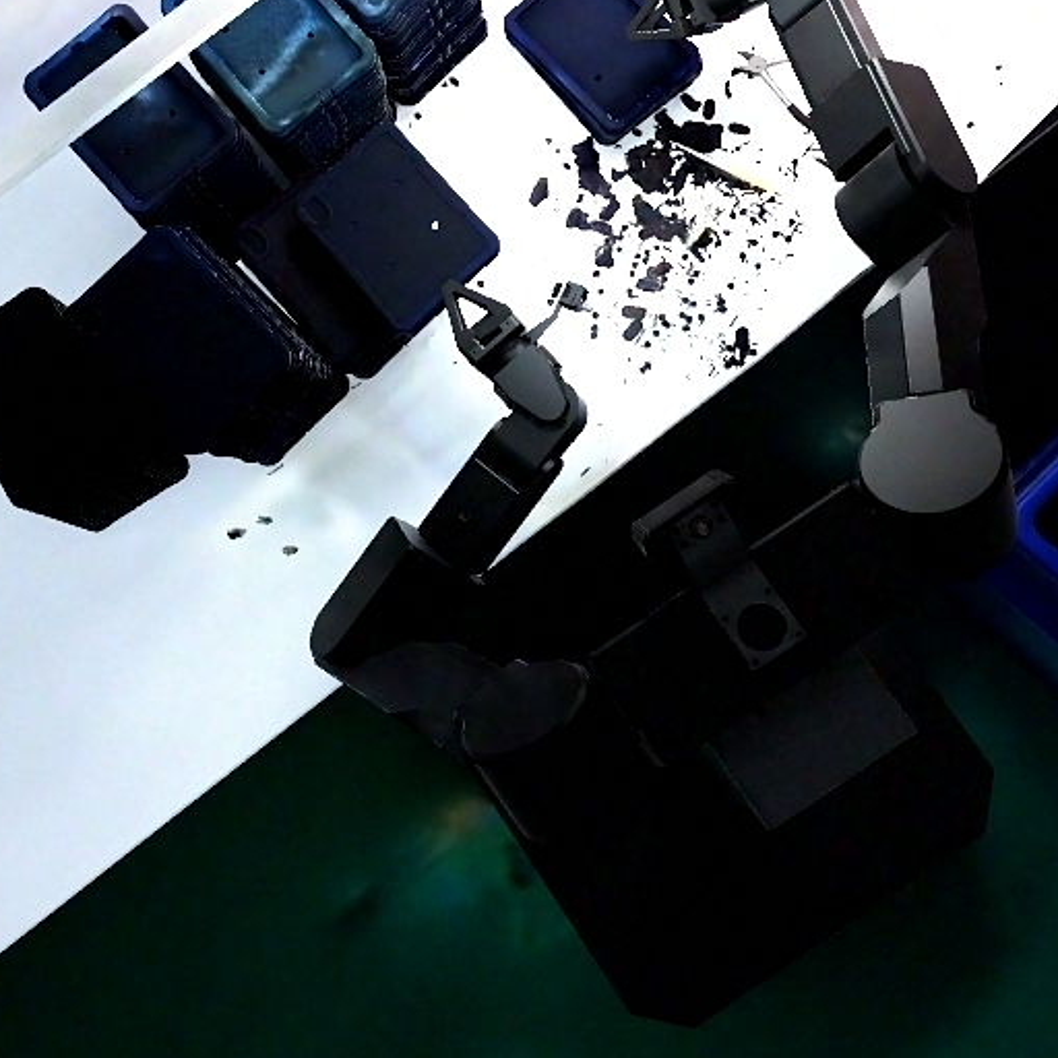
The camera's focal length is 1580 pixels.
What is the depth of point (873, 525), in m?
1.298
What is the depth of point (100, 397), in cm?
164.4
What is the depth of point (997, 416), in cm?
251.1
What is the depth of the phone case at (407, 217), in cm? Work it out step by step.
Real span ≈ 14.7 cm
Edges: (345, 274), (447, 182)
Span in the image = √((447 - 345)² + (274 - 182)²) = 137 px
Depth = focal length · real span / span in the image = 1580 · 14.7 / 137 = 169.5 cm
